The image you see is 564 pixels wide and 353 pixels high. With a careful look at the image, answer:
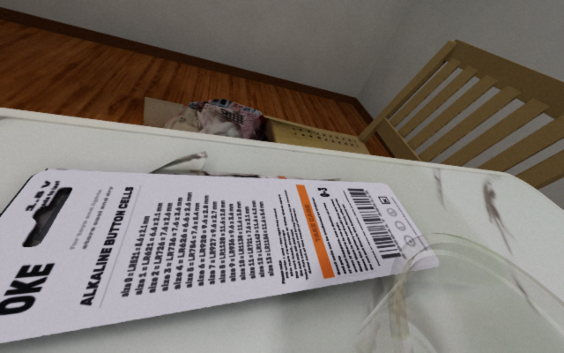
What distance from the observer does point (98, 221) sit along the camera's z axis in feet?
0.235

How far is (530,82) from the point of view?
48.4 centimetres

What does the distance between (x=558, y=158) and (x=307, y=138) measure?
611 millimetres

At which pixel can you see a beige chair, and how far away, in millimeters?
[475,61], 603 millimeters

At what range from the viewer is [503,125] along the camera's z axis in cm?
51.0

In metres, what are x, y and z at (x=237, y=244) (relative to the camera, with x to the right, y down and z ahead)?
(-0.017, 0.027, 0.079)

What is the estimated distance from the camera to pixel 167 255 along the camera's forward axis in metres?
0.070

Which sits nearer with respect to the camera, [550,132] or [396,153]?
[550,132]

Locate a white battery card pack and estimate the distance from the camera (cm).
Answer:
(290, 234), 8.9 cm

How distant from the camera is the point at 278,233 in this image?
88 mm

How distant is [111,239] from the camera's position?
69 mm

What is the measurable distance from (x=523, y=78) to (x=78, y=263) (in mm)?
825

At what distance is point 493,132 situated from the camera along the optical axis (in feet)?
1.715

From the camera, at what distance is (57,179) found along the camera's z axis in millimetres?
78

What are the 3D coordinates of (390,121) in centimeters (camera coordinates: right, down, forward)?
(43.5, -22.0, 81.7)

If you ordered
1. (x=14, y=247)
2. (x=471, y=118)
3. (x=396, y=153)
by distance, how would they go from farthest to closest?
(x=396, y=153) > (x=471, y=118) > (x=14, y=247)

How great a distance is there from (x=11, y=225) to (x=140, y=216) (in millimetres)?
34

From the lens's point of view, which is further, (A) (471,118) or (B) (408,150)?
(B) (408,150)
